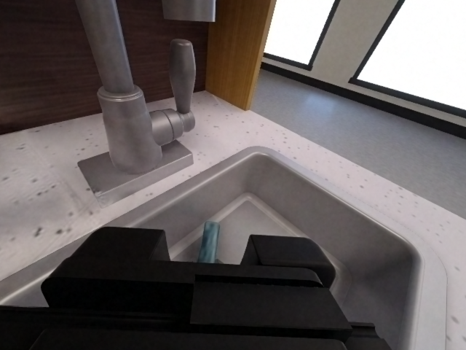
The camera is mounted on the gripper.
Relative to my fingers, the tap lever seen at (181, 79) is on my left.
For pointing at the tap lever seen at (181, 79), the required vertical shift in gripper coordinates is up.
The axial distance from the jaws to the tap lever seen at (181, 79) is 0.048 m.
